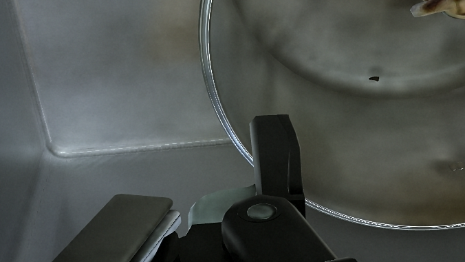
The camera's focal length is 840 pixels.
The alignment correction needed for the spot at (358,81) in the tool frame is 1.0 centimetres right and 2.6 centimetres down.
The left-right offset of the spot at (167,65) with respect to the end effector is 5.3 centimetres left.
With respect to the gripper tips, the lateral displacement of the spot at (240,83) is 3.0 centimetres left.
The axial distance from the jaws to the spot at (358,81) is 10.1 centimetres.
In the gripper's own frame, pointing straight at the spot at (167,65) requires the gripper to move down.
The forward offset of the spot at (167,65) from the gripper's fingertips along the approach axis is 10.2 centimetres.
